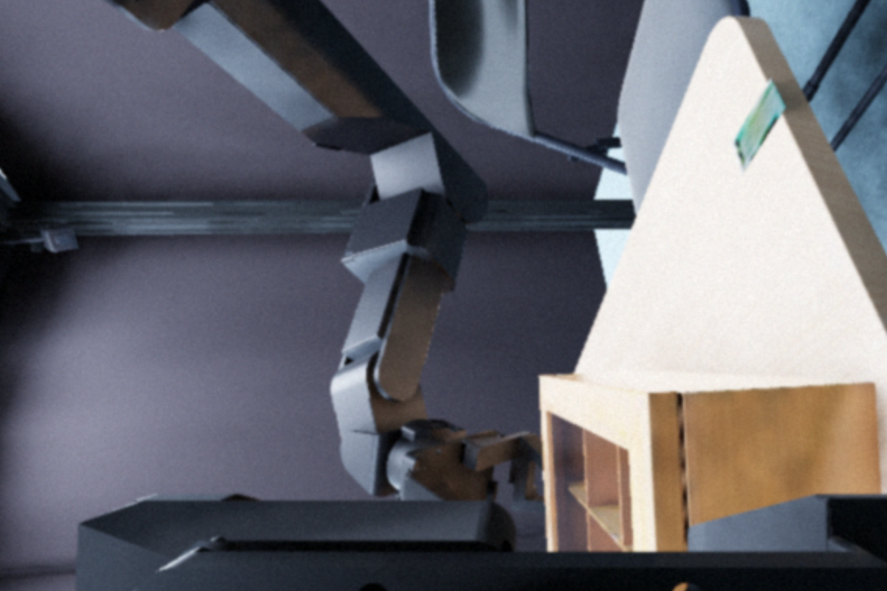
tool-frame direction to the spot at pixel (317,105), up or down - up
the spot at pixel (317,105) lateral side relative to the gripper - left
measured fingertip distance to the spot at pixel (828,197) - 18.4 cm
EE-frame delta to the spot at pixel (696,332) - right by 10.8 cm; up by 7.6 cm; forward by 17.2 cm
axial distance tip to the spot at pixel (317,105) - 29.4 cm
